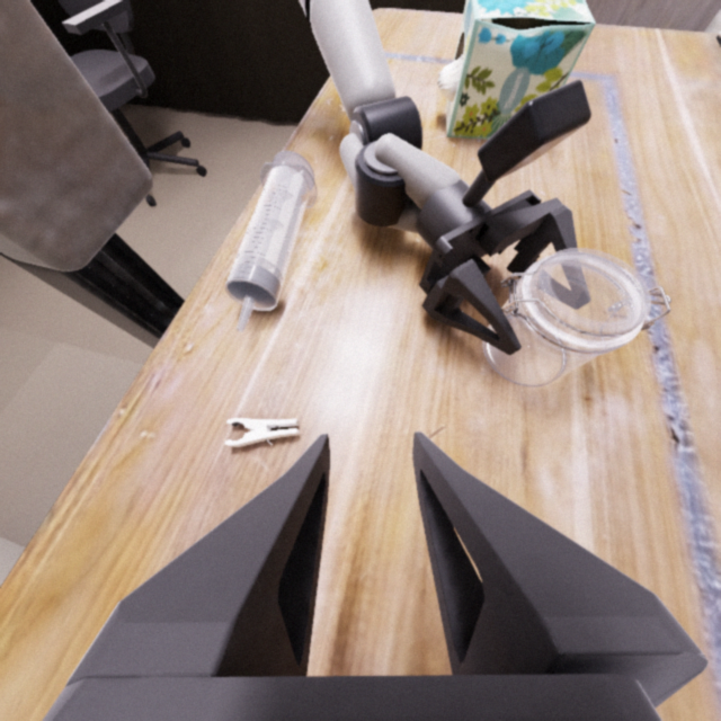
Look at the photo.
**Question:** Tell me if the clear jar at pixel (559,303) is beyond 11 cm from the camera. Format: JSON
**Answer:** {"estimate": true}

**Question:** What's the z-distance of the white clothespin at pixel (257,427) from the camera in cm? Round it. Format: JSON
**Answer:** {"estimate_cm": 22}

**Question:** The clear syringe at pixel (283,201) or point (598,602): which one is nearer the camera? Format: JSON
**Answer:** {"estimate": "point (598,602)"}

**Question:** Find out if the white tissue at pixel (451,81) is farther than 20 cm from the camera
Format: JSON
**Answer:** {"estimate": true}

